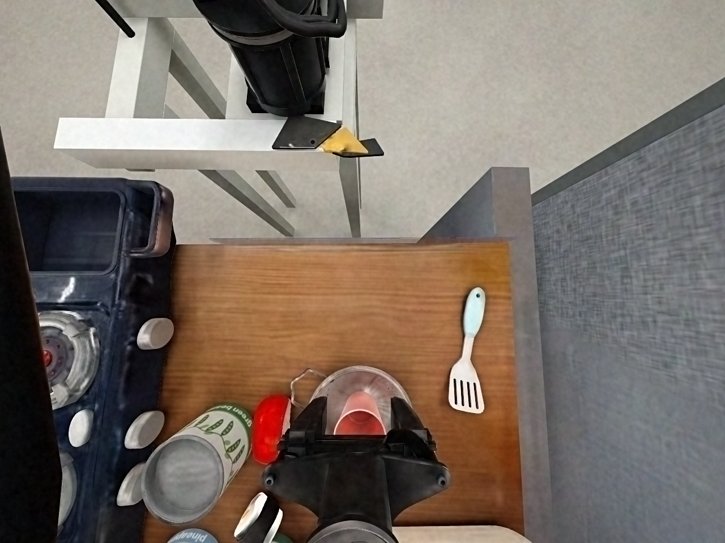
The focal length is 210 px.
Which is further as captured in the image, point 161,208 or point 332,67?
point 332,67

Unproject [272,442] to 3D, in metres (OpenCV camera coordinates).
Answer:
(-0.082, 0.156, 0.194)

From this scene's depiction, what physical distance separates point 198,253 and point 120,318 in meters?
0.09

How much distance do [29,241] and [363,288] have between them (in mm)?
357

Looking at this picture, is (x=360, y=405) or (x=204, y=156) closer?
(x=360, y=405)

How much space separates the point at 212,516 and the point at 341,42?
1.803ft

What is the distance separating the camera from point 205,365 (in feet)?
0.76

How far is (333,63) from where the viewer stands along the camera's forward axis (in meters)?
0.26

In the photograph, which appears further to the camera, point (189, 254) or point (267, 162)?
point (267, 162)

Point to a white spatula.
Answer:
(469, 371)

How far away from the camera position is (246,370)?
9.08 inches

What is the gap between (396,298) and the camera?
238 mm

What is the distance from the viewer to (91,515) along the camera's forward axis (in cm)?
17.5

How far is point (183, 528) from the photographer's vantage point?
0.21 m

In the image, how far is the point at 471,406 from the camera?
0.687ft

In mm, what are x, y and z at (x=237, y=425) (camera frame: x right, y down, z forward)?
(-120, 149, 205)

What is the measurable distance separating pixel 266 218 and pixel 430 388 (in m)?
0.74

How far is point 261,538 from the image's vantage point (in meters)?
0.18
